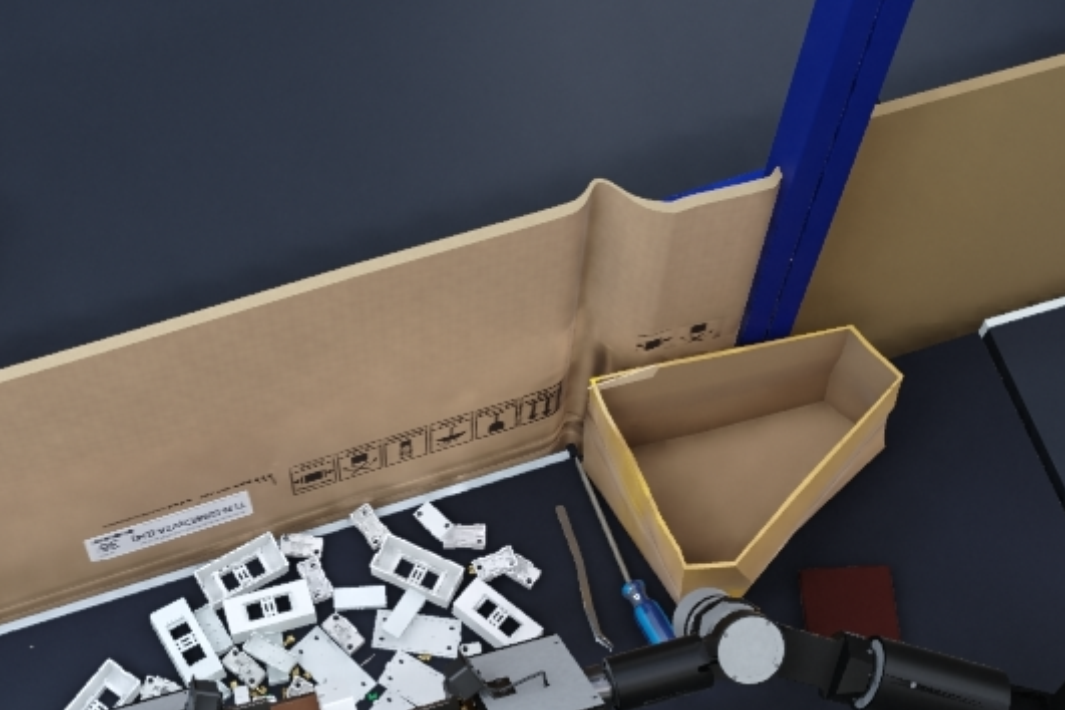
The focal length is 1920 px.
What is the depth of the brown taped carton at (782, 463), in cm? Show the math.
Real size ~ 27.0 cm
Edges: (603, 499), (884, 443)
Apparent size = sqrt((884 - 603)**2 + (499 - 443)**2) = 287 px
Distance from the camera = focal length * real size / apparent size = 1920 * 27.0 / 287 = 180.6 cm
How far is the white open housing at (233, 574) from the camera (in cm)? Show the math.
Real size ~ 7.8 cm
Edges: (204, 591), (280, 550)
Apparent size = sqrt((280 - 204)**2 + (591 - 550)**2) = 86 px
Distance from the camera = focal length * real size / apparent size = 1920 * 7.8 / 86 = 174.1 cm
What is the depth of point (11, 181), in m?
1.904
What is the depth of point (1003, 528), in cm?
179.3
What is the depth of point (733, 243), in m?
1.515
